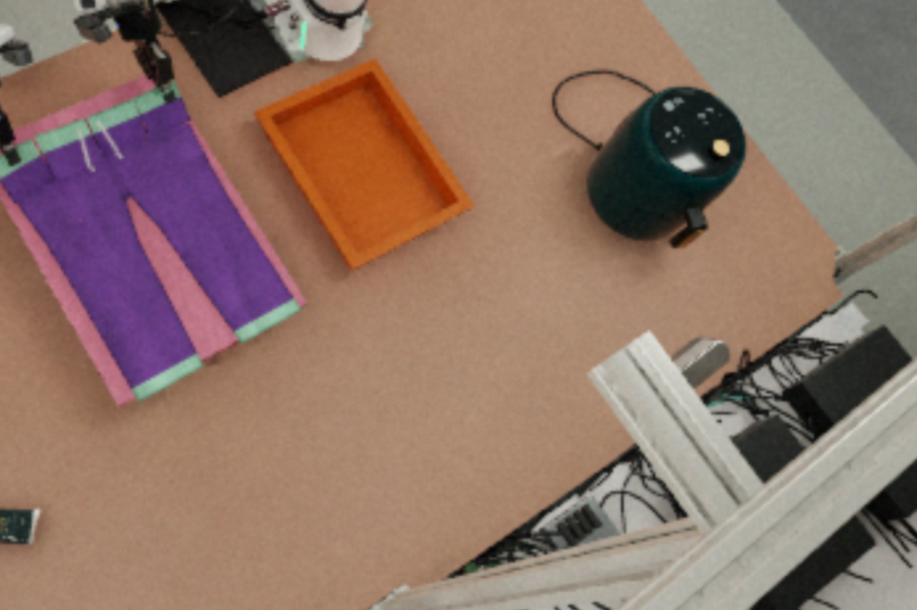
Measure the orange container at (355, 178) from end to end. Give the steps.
Real span ≈ 36.2 cm
Endpoints: (315, 84), (413, 240)
Span in pixels = sqrt((413 - 315)^2 + (240 - 84)^2) = 184 px
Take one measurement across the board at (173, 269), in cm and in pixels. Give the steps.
Real span ≈ 31.4 cm
Endpoints: (134, 200), (221, 353)
Span in pixels = sqrt((221 - 134)^2 + (353 - 200)^2) = 176 px
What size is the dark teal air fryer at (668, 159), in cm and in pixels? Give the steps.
Real span ≈ 31.6 cm
Endpoints: (625, 237), (707, 92)
Span in pixels = sqrt((707 - 625)^2 + (237 - 92)^2) = 167 px
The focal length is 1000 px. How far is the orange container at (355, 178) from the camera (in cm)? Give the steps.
Depth = focal length * real span / span in pixels = 1000 * 36.2 / 184 = 196.7 cm
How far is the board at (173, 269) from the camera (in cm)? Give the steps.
Depth = focal length * real span / span in pixels = 1000 * 31.4 / 176 = 178.4 cm
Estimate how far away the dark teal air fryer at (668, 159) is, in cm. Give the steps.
Depth = focal length * real span / span in pixels = 1000 * 31.6 / 167 = 189.2 cm
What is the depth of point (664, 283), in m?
1.981
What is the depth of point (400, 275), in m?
1.879
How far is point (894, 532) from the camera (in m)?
1.875
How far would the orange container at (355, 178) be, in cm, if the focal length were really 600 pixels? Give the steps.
Depth = focal length * real span / span in pixels = 600 * 36.2 / 184 = 118.0 cm
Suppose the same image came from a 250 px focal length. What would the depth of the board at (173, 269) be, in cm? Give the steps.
Depth = focal length * real span / span in pixels = 250 * 31.4 / 176 = 44.6 cm
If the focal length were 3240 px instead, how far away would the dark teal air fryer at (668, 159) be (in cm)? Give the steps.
Depth = focal length * real span / span in pixels = 3240 * 31.6 / 167 = 613.1 cm
